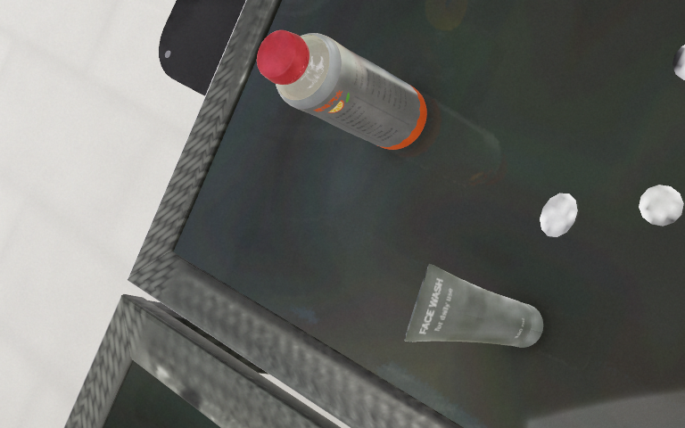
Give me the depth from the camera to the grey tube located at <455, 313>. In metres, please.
0.668 metres.
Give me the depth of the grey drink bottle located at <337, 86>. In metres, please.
0.748 metres.
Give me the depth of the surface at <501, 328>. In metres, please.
0.708 metres.
